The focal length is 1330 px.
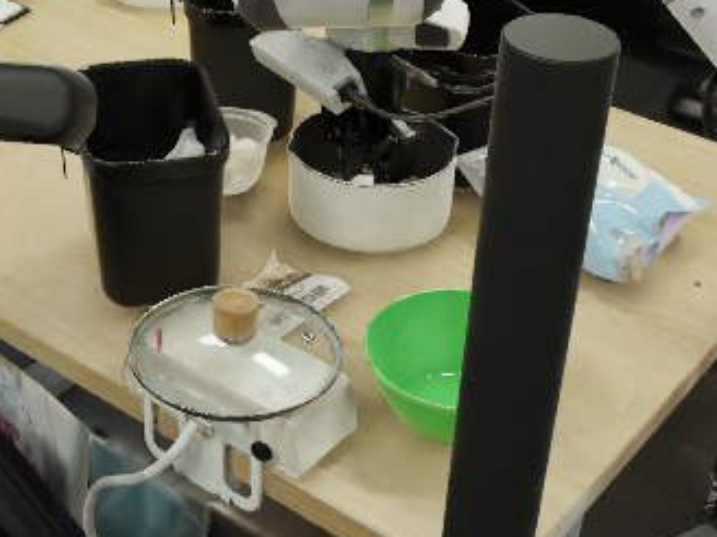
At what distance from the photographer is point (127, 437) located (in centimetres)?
213.3

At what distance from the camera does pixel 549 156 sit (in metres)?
0.327

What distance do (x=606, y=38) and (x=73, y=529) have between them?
1412mm

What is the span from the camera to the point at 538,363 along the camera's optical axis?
0.365 meters

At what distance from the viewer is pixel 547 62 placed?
0.314 m

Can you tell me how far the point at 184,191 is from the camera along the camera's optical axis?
3.627 feet

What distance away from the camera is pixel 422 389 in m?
1.108

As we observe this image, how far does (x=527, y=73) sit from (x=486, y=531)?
15.1 cm

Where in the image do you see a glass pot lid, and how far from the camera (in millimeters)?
(221,345), 1011 millimeters

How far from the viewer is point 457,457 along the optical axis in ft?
1.296

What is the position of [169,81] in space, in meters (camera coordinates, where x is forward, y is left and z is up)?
(1.243, 0.178, 0.176)

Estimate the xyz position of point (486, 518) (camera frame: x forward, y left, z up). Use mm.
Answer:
(398, -38, -75)

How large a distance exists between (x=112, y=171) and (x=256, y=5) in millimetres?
178

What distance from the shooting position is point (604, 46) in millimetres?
321
